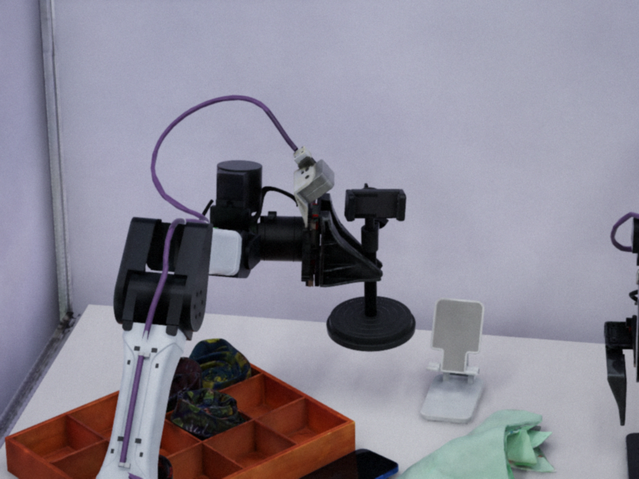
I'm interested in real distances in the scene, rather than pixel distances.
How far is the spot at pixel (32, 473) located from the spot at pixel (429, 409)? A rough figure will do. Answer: 0.5 meters
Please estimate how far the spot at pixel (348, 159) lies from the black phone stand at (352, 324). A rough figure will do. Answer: 0.3 meters
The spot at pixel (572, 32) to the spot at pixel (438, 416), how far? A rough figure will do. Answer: 0.5 meters
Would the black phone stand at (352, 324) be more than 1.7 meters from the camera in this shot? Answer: Yes
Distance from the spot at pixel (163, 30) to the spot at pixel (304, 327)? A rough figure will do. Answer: 0.5 meters
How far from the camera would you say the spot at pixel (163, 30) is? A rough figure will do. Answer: 3.3 meters
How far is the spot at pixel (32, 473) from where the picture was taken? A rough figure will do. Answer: 3.0 meters
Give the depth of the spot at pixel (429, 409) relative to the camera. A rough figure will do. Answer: 3.1 meters
